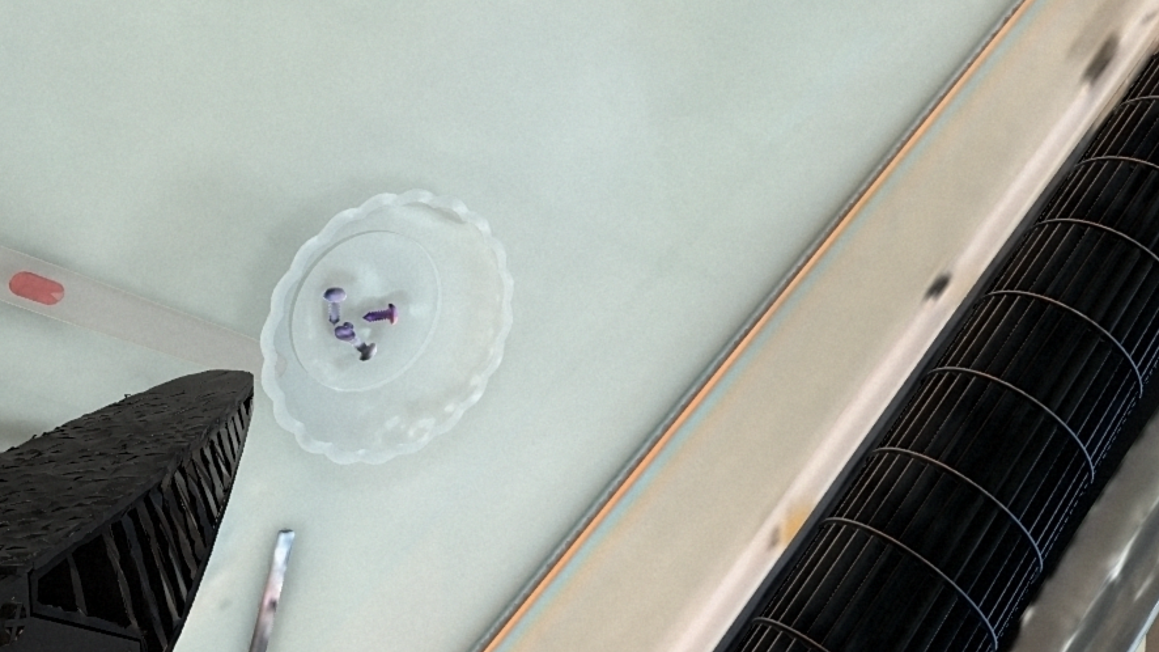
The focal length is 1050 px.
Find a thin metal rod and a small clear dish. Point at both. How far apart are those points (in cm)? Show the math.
Thin metal rod: pixel (260, 631), depth ≈ 32.7 cm
Small clear dish: pixel (414, 367), depth ≈ 34.8 cm
Gap in the image plane ≈ 9.0 cm
Depth gap = 34.8 − 32.7 = 2.1 cm
Straight-line distance = √(gap in the image plane² + depth gap²) = √(9.0² + 2.1²) = 9.2 cm
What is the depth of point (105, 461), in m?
0.142
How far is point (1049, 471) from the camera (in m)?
0.461
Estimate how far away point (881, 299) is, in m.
0.449
